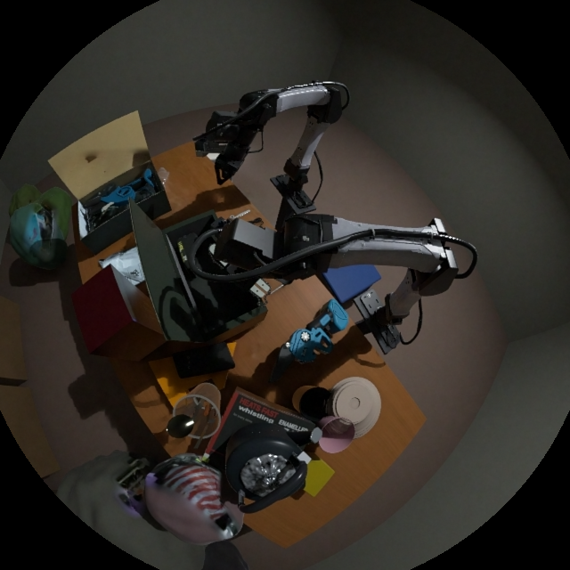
What's the distance from my viewpoint to the black power bank at x=215, y=354? [centimeters]
Looks like 51.9 cm.
Check whether the distance from the camera to the surface at x=314, y=453 is below 110 cm.
Yes.
What's the distance to the surface at x=288, y=239 from the camera position? [centimeters]
Close to 28.6 cm.
Distance between the surface at x=314, y=453 and the black power bank at x=215, y=354 please
[centimeters]
The distance is about 41.2 cm.
For the surface at x=151, y=229 and the surface at x=183, y=206, which is farther from the camera?
the surface at x=183, y=206
So how far away from us is the surface at x=142, y=345 in this picture? [centimeters]
Somewhere near 43.9 cm.
